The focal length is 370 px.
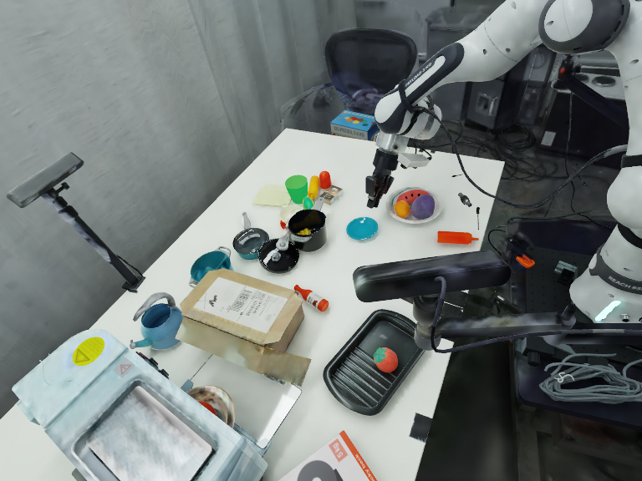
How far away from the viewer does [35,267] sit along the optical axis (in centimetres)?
108.4

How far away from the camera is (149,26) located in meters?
1.220

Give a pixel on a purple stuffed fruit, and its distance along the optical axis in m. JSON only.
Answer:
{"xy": [426, 203], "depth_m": 1.120}

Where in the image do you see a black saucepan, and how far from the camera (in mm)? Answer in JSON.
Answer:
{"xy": [308, 243], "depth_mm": 1085}

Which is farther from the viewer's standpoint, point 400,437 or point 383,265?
point 400,437

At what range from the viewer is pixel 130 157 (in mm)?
1272

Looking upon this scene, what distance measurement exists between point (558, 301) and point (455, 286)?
671 mm

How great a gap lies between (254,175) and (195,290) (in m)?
0.640

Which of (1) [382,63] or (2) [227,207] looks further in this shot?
(1) [382,63]

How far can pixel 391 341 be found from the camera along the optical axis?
889 millimetres

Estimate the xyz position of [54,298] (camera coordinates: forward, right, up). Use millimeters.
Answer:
(1157, -835, -182)

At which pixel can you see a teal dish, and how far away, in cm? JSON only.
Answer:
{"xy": [364, 225], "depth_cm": 116.9}

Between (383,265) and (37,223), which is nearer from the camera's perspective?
(383,265)

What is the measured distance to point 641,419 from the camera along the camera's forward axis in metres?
0.727

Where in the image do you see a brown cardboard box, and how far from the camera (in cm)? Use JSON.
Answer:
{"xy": [221, 298], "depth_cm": 89.5}

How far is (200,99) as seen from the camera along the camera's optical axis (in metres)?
1.493

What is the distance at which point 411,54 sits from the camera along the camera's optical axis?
1.850 metres

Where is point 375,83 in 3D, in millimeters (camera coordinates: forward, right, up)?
(2090, 310, 892)

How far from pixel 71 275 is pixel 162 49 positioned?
82.7 cm

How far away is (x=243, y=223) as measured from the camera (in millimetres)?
1215

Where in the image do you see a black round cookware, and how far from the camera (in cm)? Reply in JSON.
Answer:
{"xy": [285, 252], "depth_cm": 109.8}

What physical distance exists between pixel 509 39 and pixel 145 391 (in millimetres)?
949
